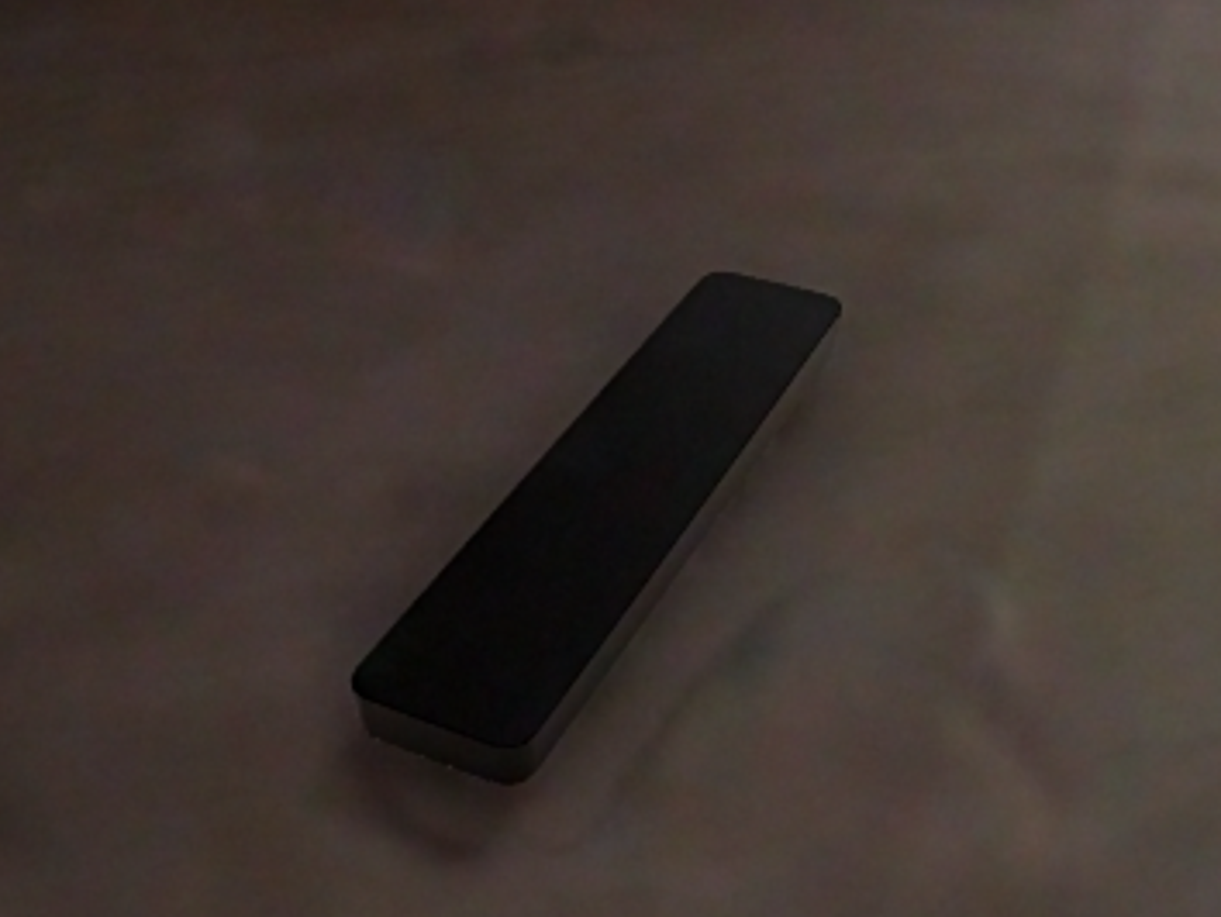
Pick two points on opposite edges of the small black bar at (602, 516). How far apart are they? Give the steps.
Real size ≈ 1.0 cm
Opposite edges: (538, 461), (675, 578)
Apparent size = √((675 - 538)² + (578 - 461)²) = 180 px
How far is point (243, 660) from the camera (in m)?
0.07
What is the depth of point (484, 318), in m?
0.09
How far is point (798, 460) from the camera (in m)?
0.09
